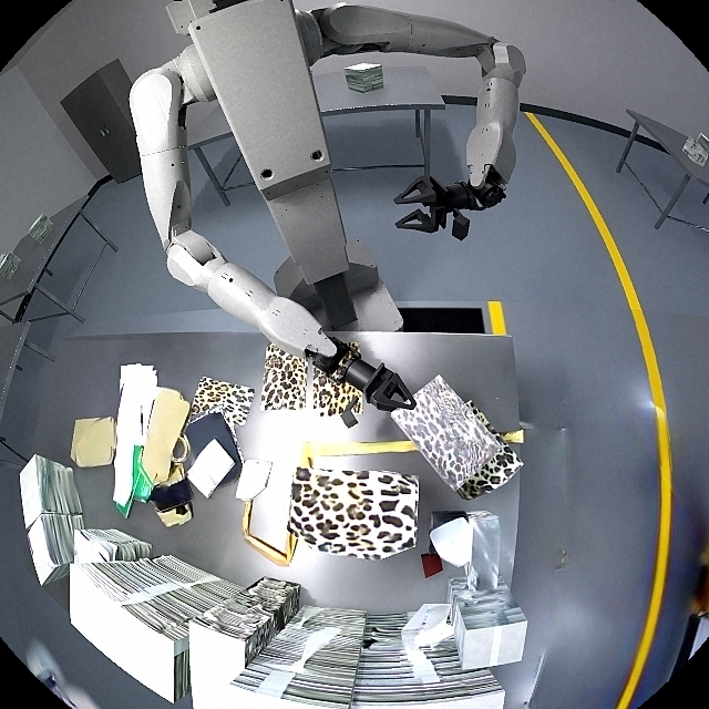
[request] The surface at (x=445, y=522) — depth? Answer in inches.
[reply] In this image, the depth of the surface at (x=445, y=522) is roughly 21.0 inches.
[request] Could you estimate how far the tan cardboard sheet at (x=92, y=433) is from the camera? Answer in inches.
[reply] From where the picture was taken, the tan cardboard sheet at (x=92, y=433) is about 32.5 inches away.
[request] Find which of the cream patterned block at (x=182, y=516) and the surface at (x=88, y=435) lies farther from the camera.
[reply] Between the cream patterned block at (x=182, y=516) and the surface at (x=88, y=435), the more distant from the lens is the surface at (x=88, y=435).
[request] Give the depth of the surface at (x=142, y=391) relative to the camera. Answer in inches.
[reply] From where the picture was taken, the surface at (x=142, y=391) is about 34.1 inches away.
